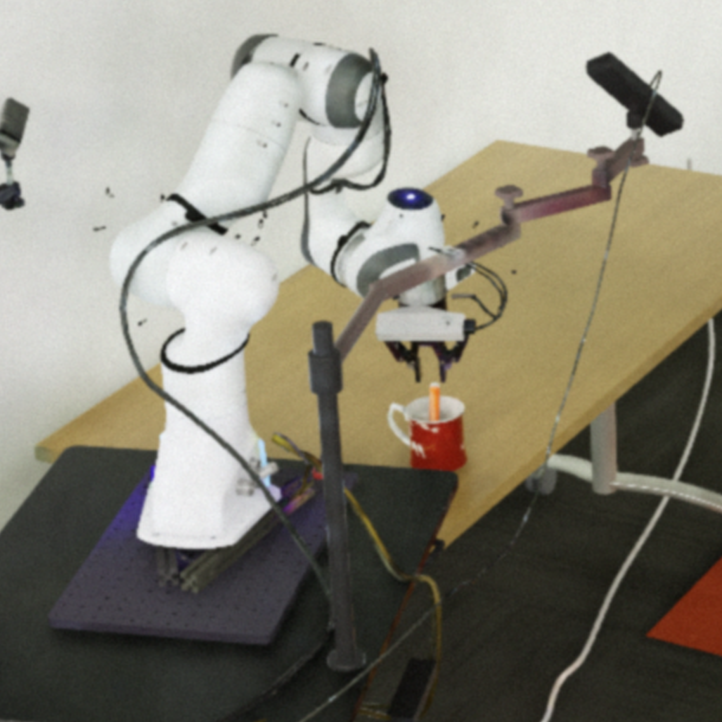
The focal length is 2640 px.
What's the range from the camera to the red mug at pixel x=435, y=451? Round it. Answer in a sentence.
The red mug at pixel x=435, y=451 is at a depth of 4.1 m.

Taking the point at x=21, y=599 as the reference, how far behind it is the point at x=530, y=49 in depth? Round it. Answer in a sentence.
Taking the point at x=21, y=599 as the reference, the point at x=530, y=49 is farther away by 2.0 m.

please estimate depth for the point at x=51, y=547
Round it. Answer in a sentence.
The point at x=51, y=547 sits 3.6 m from the camera.

Order the point at x=707, y=707 and the point at x=199, y=168 by distance to the camera: which is closest? Answer in a sentence.
Between the point at x=707, y=707 and the point at x=199, y=168, the one closer to the camera is the point at x=199, y=168.

